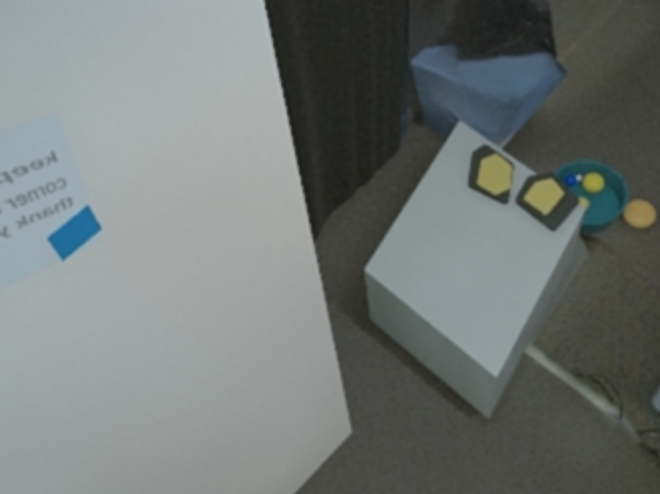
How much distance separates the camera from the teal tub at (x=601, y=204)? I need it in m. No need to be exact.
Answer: 2.7 m
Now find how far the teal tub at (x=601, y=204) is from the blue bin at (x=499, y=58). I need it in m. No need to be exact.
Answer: 0.6 m
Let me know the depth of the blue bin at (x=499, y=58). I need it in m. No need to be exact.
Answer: 2.6 m
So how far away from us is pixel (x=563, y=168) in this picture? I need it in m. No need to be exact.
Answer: 2.7 m
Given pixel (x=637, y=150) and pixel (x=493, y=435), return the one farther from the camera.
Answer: pixel (x=637, y=150)
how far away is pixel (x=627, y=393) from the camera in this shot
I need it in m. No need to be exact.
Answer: 2.4 m
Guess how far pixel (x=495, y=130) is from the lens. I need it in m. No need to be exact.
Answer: 2.6 m
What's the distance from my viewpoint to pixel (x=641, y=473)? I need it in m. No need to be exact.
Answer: 2.3 m
